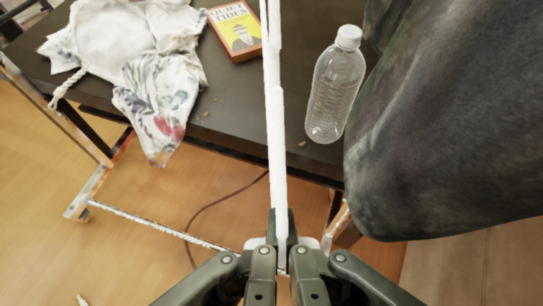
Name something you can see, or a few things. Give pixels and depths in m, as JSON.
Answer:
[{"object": "rope cord", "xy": [79, 74], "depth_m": 0.549}, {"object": "white patterned crumpled cloth", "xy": [129, 55], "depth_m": 0.525}, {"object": "clothes rack", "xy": [98, 178], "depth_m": 0.817}, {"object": "water bottle", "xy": [330, 106], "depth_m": 0.385}, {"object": "yellow book", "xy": [238, 22], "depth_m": 0.624}]

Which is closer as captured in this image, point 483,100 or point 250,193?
point 483,100

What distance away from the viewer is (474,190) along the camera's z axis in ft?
0.479

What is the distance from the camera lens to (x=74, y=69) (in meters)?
0.574

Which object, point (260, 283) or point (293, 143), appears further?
point (293, 143)

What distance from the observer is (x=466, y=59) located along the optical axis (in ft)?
0.446

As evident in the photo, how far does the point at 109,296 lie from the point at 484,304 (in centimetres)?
86.5

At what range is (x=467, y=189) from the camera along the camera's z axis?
0.148m

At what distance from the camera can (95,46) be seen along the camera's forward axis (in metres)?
0.533

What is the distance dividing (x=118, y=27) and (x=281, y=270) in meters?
0.663

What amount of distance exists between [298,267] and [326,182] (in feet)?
1.901

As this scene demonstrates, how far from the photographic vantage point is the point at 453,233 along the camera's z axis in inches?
7.81

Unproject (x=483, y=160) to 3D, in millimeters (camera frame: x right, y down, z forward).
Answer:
(102, 4, 130)

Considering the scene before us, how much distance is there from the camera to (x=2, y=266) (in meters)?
0.799

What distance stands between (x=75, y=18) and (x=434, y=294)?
0.904 m

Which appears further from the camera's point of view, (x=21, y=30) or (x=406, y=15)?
(x=21, y=30)

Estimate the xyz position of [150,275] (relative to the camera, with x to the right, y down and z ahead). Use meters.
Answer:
(-0.351, 0.357, 0.786)

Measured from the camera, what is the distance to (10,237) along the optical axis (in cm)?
84.2
